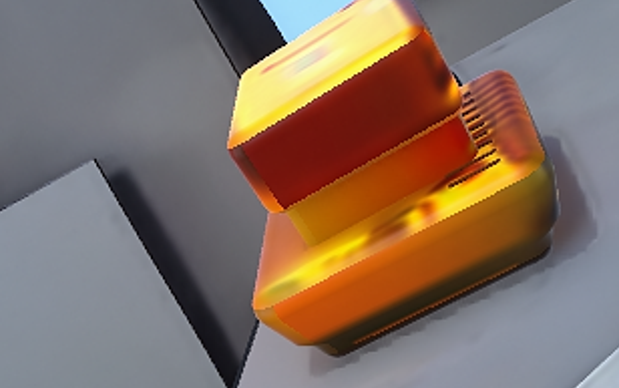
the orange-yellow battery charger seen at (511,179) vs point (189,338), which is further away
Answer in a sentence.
Of the two, the orange-yellow battery charger seen at (511,179) and point (189,338), the farther is point (189,338).
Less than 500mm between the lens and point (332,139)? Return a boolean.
True
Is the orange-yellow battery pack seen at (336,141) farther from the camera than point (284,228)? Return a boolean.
False
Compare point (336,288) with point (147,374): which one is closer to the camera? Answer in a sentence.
Weighing point (336,288) against point (147,374) for camera distance, the nearer is point (336,288).
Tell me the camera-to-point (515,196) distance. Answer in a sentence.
Measured from the camera, point (515,196) is 346mm away.
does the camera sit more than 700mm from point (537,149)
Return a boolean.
False
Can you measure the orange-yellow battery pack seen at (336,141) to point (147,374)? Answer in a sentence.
The distance from the orange-yellow battery pack seen at (336,141) to point (147,374) is 1381mm.
